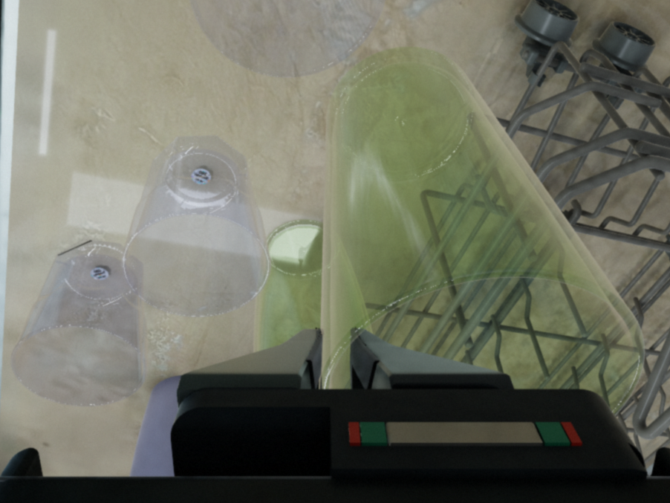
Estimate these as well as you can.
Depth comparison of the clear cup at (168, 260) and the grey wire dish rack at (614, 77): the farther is the clear cup.
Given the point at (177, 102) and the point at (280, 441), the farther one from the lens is the point at (177, 102).
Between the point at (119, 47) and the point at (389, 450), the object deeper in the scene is the point at (119, 47).
